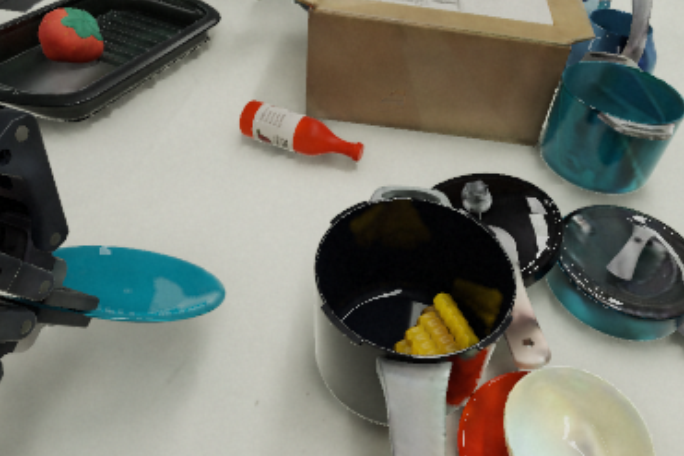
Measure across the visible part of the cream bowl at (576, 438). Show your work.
True span ≈ 7.8 cm
Edges: (505, 432), (650, 432)
Apparent span = 650 - 505 = 145 px
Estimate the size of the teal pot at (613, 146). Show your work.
True span ≈ 11.0 cm
Edges: (555, 95), (663, 156)
Apparent span = sqrt((663 - 555)^2 + (156 - 95)^2) = 124 px
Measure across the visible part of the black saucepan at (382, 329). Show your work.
True span ≈ 9.8 cm
Edges: (315, 304), (484, 369)
Apparent span = sqrt((484 - 315)^2 + (369 - 304)^2) = 181 px
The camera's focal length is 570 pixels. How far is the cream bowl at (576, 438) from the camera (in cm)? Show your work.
Depth = focal length * true span / apparent span = 570 * 7.8 / 145 = 30.7 cm
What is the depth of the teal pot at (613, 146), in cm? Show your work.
Depth = focal length * true span / apparent span = 570 * 11.0 / 124 = 50.6 cm
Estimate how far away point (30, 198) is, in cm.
20.2
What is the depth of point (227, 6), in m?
0.70
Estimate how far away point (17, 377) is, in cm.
31.8
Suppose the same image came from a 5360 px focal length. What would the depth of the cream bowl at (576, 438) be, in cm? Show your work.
Depth = focal length * true span / apparent span = 5360 * 7.8 / 145 = 288.3 cm
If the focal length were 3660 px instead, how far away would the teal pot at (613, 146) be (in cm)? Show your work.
Depth = focal length * true span / apparent span = 3660 * 11.0 / 124 = 324.7 cm
